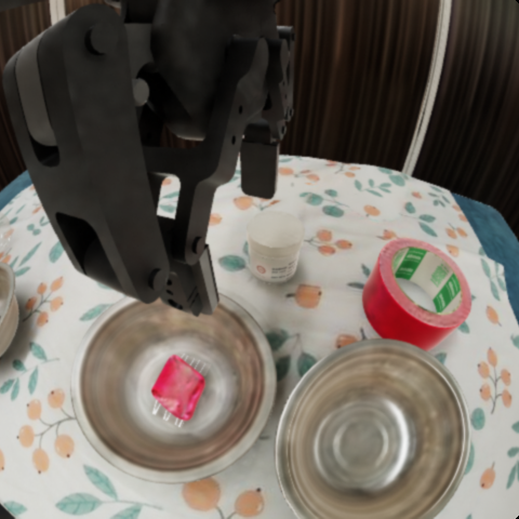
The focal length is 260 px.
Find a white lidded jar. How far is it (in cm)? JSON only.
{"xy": [280, 271], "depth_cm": 22.7}
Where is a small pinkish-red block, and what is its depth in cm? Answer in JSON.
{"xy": [176, 400], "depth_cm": 15.5}
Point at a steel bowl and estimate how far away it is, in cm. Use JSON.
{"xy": [137, 336], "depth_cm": 18.0}
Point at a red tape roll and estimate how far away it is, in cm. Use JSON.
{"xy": [403, 318], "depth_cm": 16.9}
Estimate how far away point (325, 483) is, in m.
0.12
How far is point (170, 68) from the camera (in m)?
0.04
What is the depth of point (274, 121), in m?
0.11
